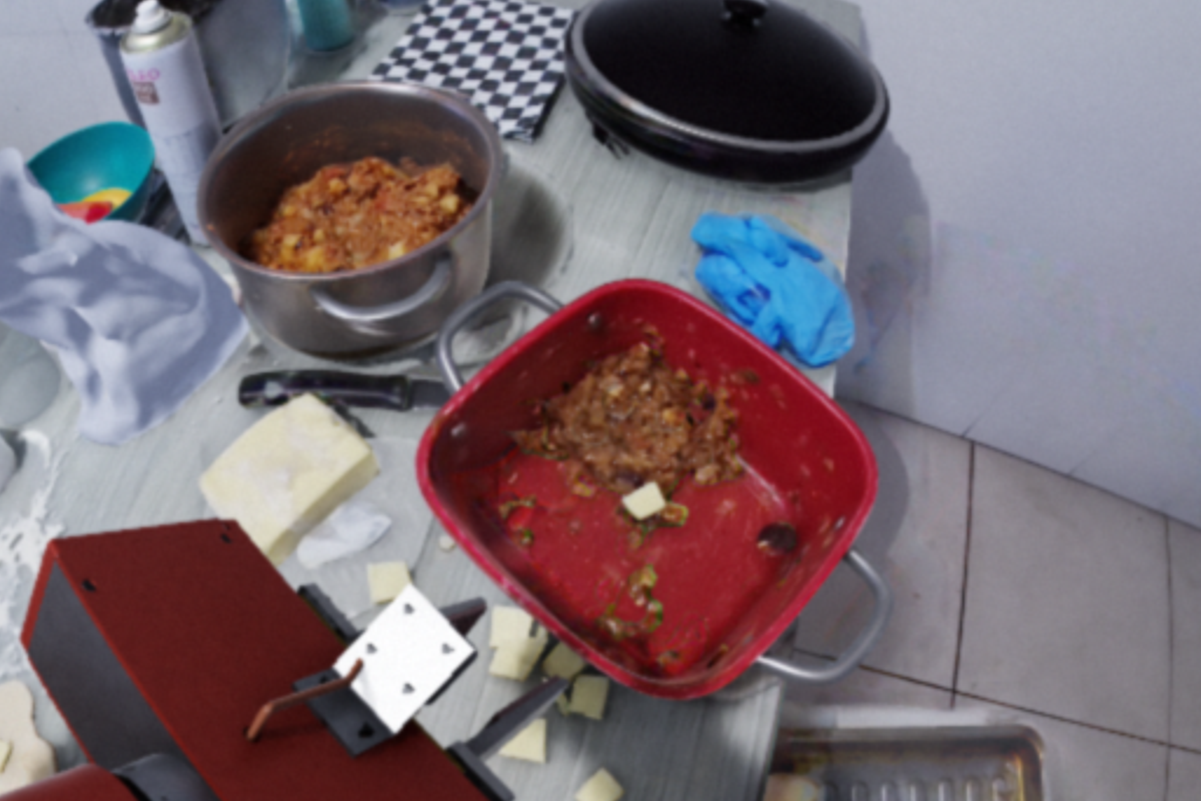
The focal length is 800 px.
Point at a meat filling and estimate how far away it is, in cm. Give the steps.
Pixel: (659, 460)
Edges: (578, 494), (683, 373)
Span in the image = sqrt((683 - 578)^2 + (494 - 373)^2) = 160 px
Actual span: about 12.2 cm
Distance from the camera = focal length * actual span / span in the image = 800 * 12.2 / 160 = 61.0 cm
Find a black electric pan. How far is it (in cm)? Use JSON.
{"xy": [773, 169], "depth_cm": 71.2}
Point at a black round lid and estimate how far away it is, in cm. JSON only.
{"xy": [794, 73], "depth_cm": 71.1}
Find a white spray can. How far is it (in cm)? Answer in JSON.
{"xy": [167, 108], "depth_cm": 51.2}
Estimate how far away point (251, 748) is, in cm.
17.8
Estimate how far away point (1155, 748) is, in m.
1.525
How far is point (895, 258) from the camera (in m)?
1.418
